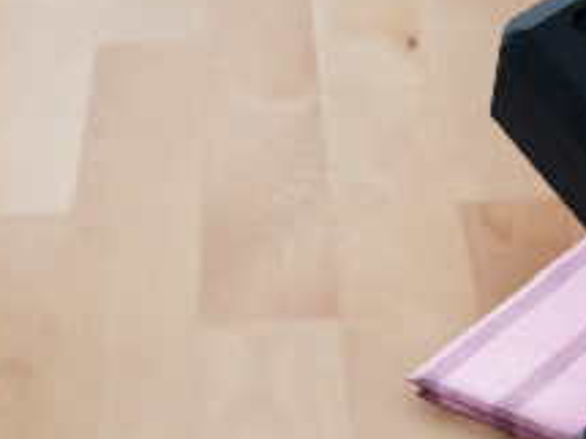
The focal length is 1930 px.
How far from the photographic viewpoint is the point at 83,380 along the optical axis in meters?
0.571

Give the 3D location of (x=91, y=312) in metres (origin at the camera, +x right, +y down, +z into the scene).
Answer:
(-0.062, 0.029, 0.604)

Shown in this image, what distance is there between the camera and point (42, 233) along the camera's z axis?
0.649 m

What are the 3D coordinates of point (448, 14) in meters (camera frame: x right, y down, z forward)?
(0.063, -0.084, 0.790)

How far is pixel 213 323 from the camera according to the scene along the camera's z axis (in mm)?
594

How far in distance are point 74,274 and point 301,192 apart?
3.40 inches

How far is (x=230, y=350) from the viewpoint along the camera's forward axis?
1.905 ft

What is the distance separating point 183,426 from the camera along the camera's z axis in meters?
0.548

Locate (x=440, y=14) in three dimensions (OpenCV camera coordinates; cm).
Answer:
(6.0, -8.4, 79.1)

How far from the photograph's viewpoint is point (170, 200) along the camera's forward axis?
664 mm

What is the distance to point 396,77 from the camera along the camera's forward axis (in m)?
0.741

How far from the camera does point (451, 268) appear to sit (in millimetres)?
615

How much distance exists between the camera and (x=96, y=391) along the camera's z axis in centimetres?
56.6

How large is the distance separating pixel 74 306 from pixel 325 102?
0.520 feet

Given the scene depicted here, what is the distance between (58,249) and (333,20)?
0.655ft
